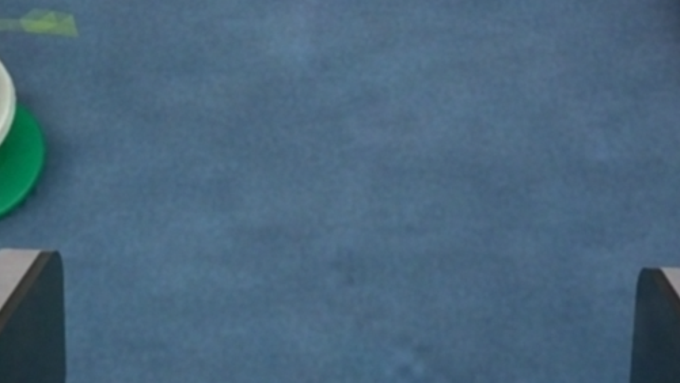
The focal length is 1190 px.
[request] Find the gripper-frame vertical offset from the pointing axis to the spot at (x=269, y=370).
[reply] 0.071 m down.
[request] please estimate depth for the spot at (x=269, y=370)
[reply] 0.286 m.
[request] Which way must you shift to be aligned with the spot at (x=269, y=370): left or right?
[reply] Left.
